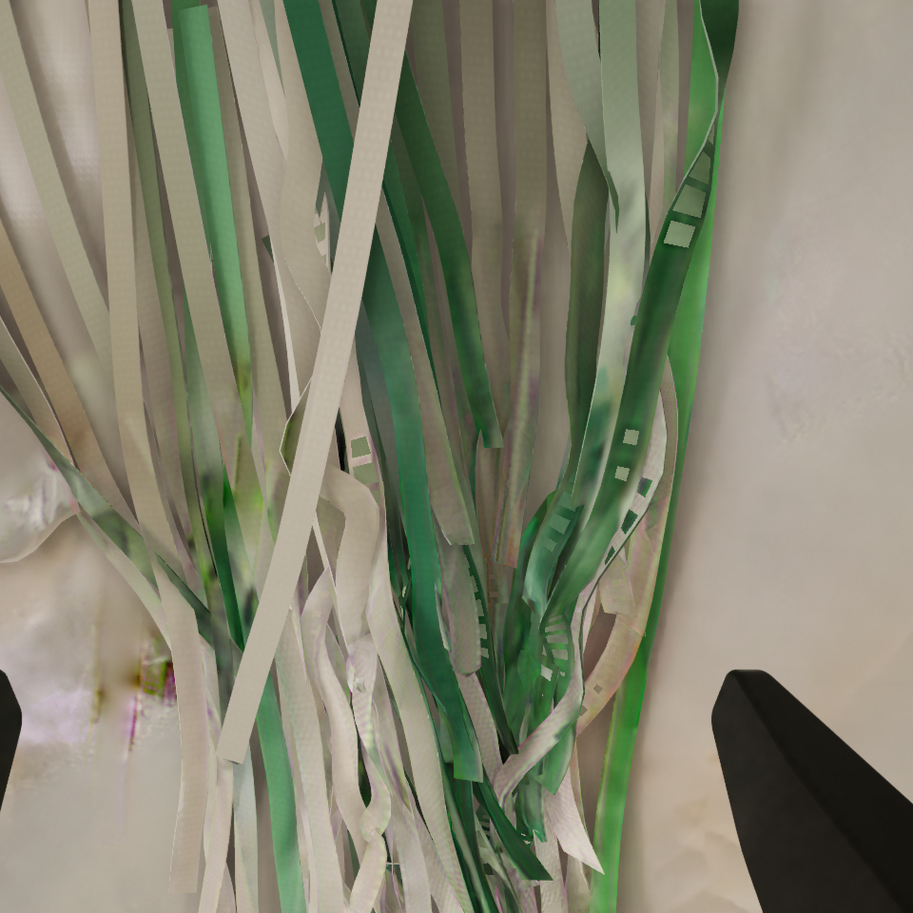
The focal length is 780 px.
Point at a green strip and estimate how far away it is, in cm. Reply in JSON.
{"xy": [220, 175], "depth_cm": 24.0}
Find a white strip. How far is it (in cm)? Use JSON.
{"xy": [332, 374], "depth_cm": 22.1}
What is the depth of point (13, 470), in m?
0.266
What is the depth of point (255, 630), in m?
0.238
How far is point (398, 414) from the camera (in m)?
0.227
